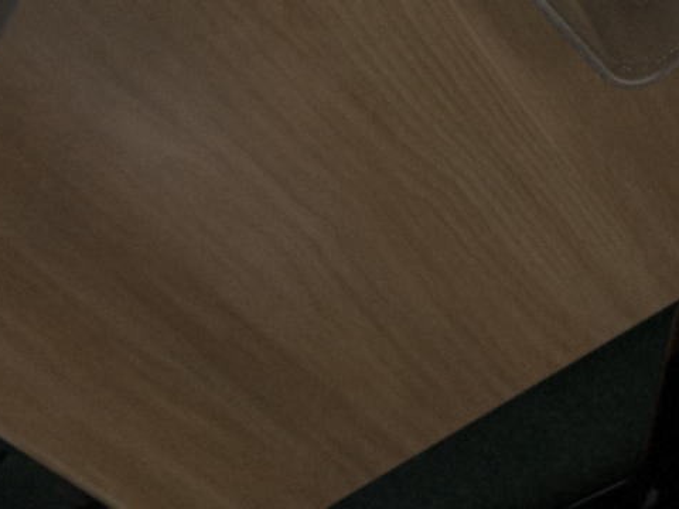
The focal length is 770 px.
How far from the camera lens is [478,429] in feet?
4.67

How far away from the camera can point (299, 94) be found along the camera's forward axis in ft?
1.35

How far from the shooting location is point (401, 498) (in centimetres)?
151.3

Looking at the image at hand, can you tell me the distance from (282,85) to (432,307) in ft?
0.58

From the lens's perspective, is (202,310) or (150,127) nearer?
(150,127)

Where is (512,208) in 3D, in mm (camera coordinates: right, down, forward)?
(103, -27, 460)

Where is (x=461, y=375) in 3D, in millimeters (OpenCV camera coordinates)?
(84, 83, 529)

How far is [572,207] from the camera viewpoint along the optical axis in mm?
462

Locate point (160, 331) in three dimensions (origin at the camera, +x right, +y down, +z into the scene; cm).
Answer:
(-11.4, 4.9, 48.9)

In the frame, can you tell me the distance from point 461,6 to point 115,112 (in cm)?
18.9

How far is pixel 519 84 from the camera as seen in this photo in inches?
16.44

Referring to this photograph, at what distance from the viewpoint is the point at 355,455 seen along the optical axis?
0.56m

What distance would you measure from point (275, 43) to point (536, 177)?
0.17m

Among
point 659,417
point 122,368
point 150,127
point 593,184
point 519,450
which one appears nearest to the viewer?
point 659,417

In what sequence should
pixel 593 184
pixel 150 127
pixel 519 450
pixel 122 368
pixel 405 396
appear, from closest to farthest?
pixel 150 127 < pixel 593 184 < pixel 122 368 < pixel 405 396 < pixel 519 450

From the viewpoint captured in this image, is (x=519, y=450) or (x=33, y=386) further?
(x=519, y=450)

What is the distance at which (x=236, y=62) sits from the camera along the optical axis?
399 millimetres

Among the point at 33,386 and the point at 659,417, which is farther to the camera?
the point at 33,386

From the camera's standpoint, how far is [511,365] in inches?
20.75

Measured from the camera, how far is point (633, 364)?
1.36 metres

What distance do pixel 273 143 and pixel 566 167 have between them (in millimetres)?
169

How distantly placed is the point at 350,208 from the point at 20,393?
25.6cm

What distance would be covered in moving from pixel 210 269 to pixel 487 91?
0.631 ft
